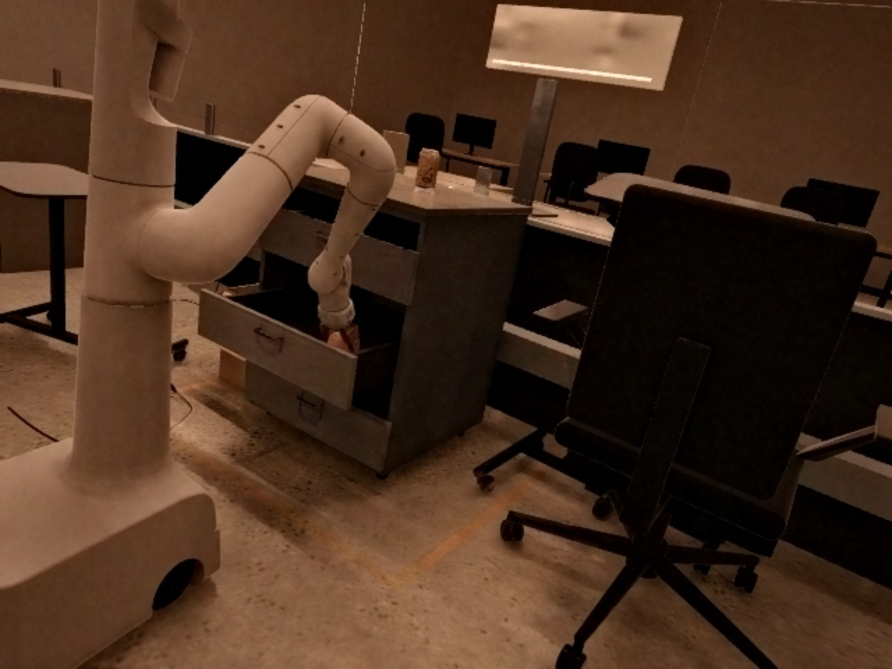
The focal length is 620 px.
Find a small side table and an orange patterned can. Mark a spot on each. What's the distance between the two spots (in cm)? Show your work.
Small side table: pixel (25, 177), depth ≈ 203.8 cm
Orange patterned can: pixel (428, 162), depth ≈ 195.3 cm
Difference across the image ≈ 132.1 cm
Depth difference = 203.8 - 195.3 = 8.5 cm
Straight-line distance = sqrt(difference across the image^2 + depth difference^2) = sqrt(132.1^2 + 8.5^2) = 132.4 cm
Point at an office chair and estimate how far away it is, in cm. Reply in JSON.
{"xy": [703, 413], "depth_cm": 115.8}
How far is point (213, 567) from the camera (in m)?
1.377
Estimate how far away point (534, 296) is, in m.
2.245
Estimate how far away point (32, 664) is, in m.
1.022
